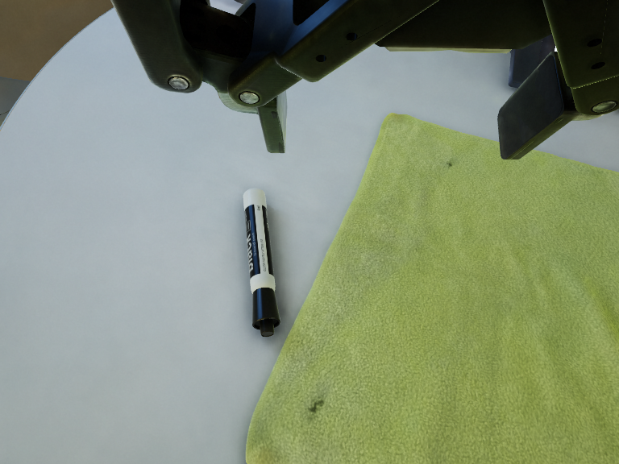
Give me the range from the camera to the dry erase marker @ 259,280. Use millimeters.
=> 253 millimeters
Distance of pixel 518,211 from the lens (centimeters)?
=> 33.7 centimeters
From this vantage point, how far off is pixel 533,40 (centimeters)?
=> 8.4 centimeters
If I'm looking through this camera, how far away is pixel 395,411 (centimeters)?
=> 22.3 centimeters
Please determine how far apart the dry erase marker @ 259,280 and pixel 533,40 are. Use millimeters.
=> 204 millimeters
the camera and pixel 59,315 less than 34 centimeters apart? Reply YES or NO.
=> YES
